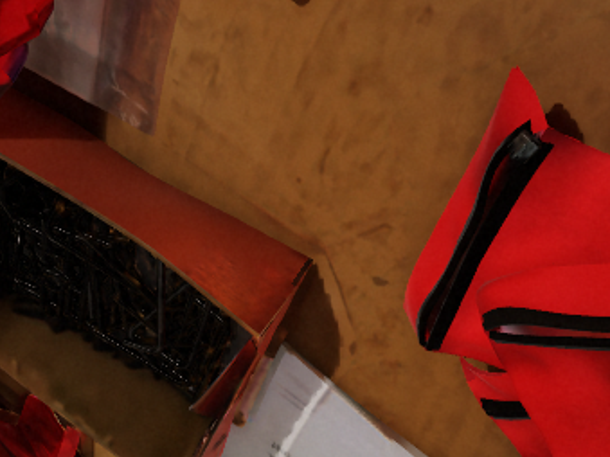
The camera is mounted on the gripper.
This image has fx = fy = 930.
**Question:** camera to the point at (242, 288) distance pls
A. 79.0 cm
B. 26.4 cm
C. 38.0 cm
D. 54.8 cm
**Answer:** C

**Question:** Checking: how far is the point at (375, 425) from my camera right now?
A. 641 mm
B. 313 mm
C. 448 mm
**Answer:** C

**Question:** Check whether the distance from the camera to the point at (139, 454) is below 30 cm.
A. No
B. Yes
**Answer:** A

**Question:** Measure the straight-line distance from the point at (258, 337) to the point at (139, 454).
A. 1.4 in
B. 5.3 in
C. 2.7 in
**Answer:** B

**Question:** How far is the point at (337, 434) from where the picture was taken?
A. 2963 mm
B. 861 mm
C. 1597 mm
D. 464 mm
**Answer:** D

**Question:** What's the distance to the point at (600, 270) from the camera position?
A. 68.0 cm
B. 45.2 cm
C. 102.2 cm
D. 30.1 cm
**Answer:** D

